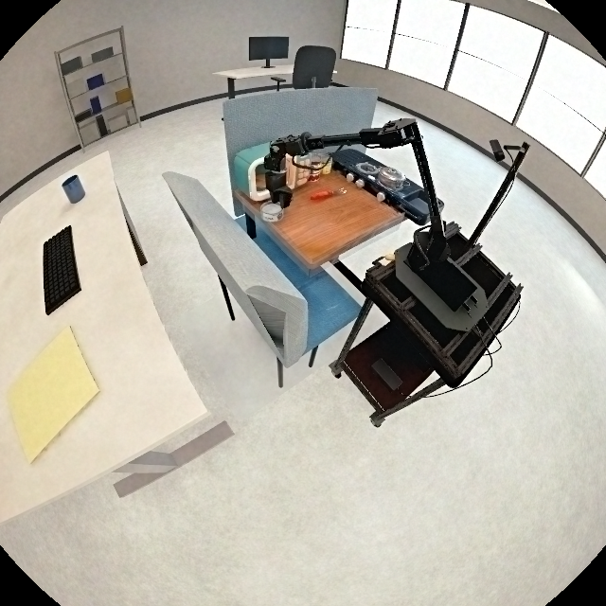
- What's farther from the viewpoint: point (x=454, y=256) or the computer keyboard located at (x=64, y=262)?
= point (x=454, y=256)
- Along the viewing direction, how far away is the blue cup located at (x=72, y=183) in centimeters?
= 67.7
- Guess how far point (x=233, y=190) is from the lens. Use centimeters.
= 82.0
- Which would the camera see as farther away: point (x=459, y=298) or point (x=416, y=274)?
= point (x=416, y=274)
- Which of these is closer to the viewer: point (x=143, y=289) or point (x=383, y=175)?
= point (x=143, y=289)
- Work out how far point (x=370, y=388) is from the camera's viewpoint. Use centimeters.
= 100.6
